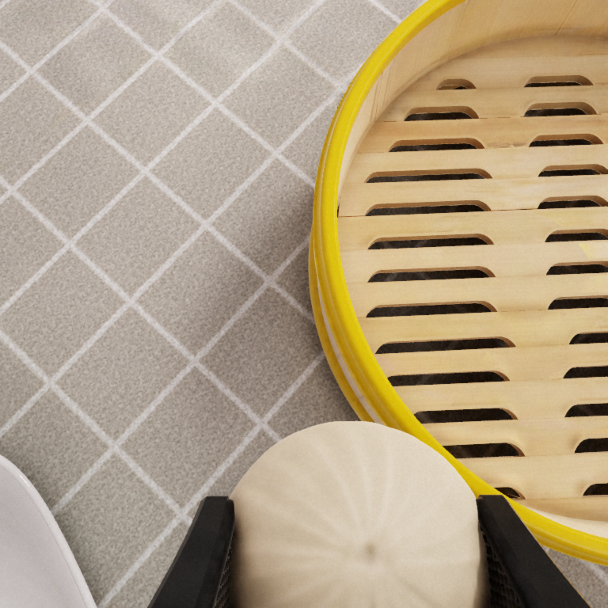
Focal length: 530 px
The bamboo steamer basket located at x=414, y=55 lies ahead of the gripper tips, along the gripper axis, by 16 cm.
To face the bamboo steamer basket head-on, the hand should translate 3 cm right and 8 cm up.
